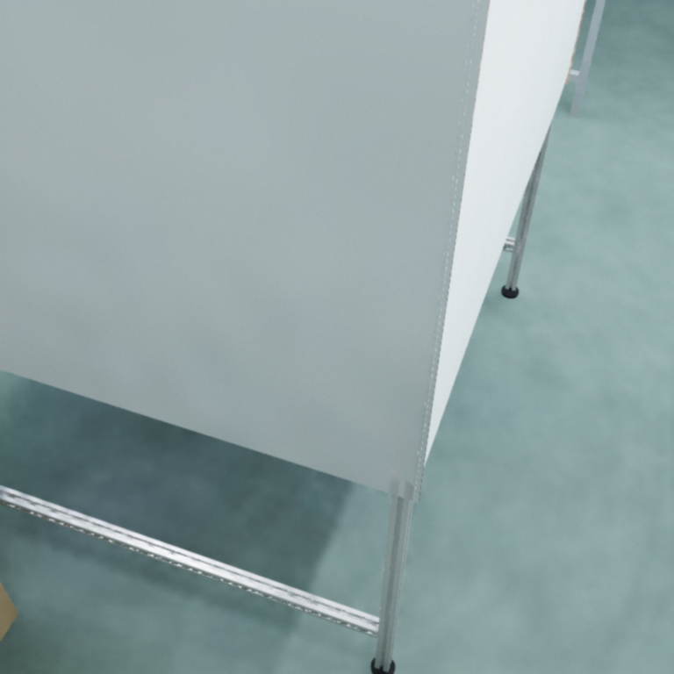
[request] Work out how much farther the surface at (x=303, y=537) lies from the camera than the surface at (x=53, y=182) does.
[reply] around 0.96 metres
[request] Of the surface at (x=376, y=445) and the surface at (x=483, y=430), which has the smaller depth?
[reply] the surface at (x=376, y=445)
[request] nearer the camera? the surface at (x=638, y=444) or the surface at (x=520, y=89)
[reply] the surface at (x=520, y=89)
[request] The surface at (x=89, y=198) is how far from the camera?
[reply] around 1.13 metres
